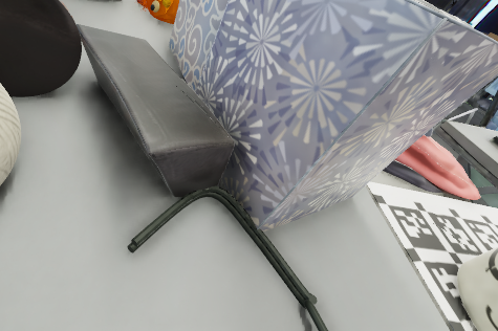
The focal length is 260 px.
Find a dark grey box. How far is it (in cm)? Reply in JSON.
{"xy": [153, 95], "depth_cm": 13.8}
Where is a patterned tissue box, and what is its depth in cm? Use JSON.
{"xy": [304, 88], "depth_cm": 11.6}
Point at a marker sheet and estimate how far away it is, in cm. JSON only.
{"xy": [440, 251], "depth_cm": 21.3}
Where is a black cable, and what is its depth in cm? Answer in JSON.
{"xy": [271, 256], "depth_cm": 14.7}
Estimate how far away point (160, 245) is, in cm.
13.3
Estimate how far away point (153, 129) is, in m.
0.118
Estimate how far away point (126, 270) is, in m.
0.119
